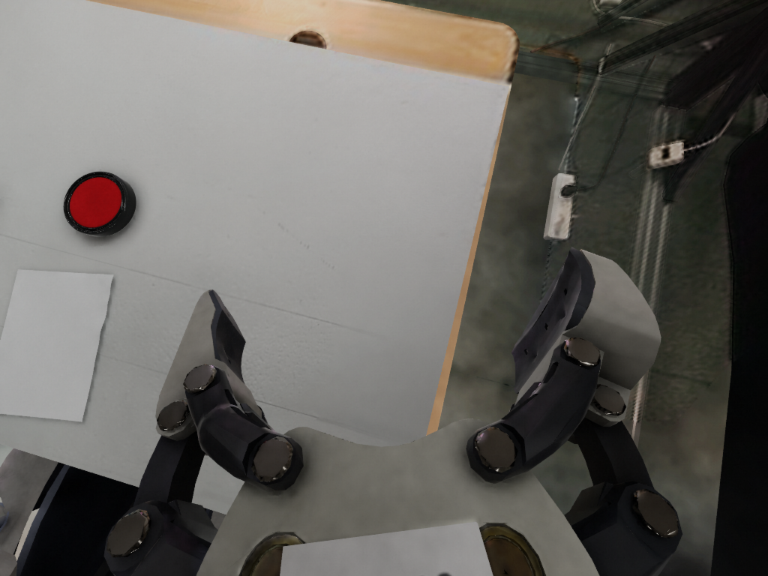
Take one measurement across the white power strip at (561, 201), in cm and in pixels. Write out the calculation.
Physical span ~ 21.3 cm
Edges: (555, 240), (566, 174)
Apparent span = sqrt((566 - 555)**2 + (240 - 174)**2) = 67 px
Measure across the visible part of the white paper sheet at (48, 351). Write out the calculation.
Physical span ~ 14.6 cm
Edges: (36, 416), (63, 272)
Apparent span = sqrt((63 - 36)**2 + (416 - 272)**2) = 147 px
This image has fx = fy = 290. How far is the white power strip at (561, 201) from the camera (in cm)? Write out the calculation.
Depth = focal length * physical span / apparent span = 290 * 21.3 / 67 = 92.2 cm
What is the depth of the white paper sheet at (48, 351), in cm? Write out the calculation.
Depth = focal length * physical span / apparent span = 290 * 14.6 / 147 = 28.8 cm
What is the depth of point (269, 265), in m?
0.303
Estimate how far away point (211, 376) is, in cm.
7.5
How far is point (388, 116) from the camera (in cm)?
32.1
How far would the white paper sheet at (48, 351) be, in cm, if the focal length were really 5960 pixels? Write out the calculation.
Depth = focal length * physical span / apparent span = 5960 * 14.6 / 147 = 591.9 cm
